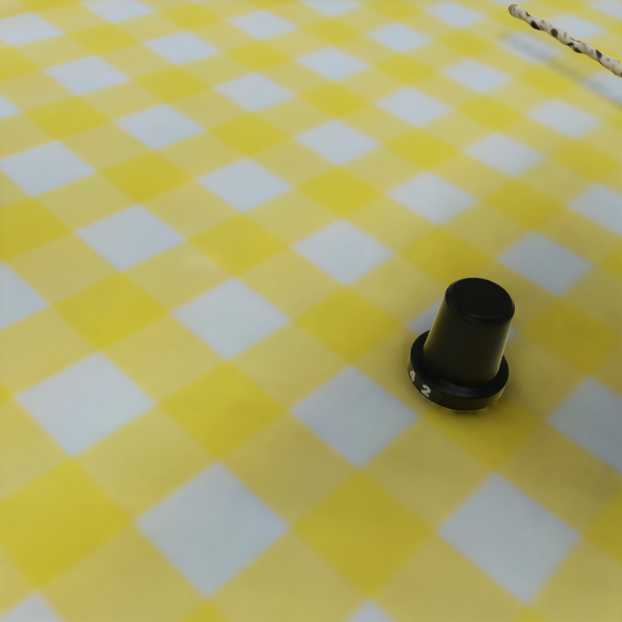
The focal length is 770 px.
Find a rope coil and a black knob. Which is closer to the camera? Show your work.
Rope coil: at (588, 48), depth ≈ 40.5 cm
Black knob: at (470, 364), depth ≈ 22.3 cm
Comparison: 22.3 < 40.5
Closer: black knob
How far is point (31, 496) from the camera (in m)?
0.195
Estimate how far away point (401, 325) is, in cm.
25.8
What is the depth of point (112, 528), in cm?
19.1
